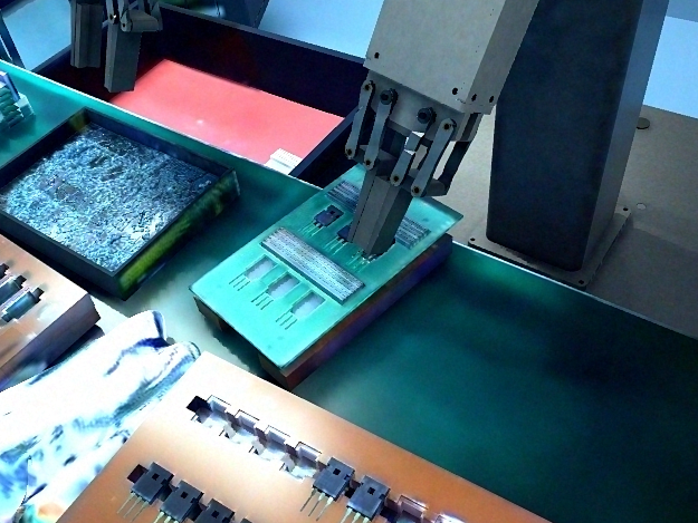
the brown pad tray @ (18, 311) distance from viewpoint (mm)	544
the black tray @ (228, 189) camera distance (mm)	660
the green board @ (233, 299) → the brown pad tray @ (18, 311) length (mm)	168
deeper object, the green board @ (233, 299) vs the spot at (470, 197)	spot at (470, 197)
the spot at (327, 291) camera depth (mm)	545
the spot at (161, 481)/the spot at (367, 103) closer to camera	spot at (161, 481)
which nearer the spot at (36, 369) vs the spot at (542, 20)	spot at (36, 369)
